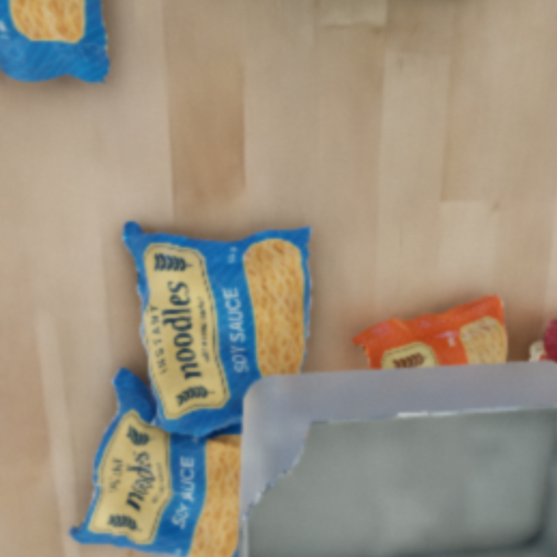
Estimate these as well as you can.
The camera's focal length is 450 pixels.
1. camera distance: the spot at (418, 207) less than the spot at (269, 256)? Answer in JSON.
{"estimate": false}
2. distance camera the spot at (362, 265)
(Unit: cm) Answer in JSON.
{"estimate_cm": 32.3}
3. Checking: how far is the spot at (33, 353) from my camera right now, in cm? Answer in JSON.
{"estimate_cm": 29.1}
